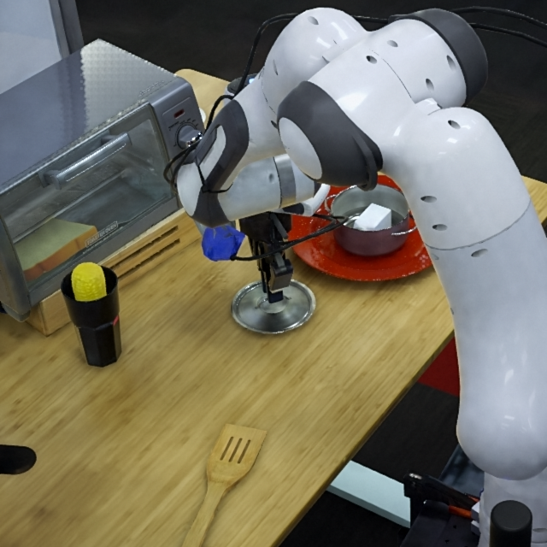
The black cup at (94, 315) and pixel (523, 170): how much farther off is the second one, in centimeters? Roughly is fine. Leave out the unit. 177
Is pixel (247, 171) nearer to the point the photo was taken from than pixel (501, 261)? No.
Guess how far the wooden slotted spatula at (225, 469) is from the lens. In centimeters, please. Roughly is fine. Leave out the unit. 175
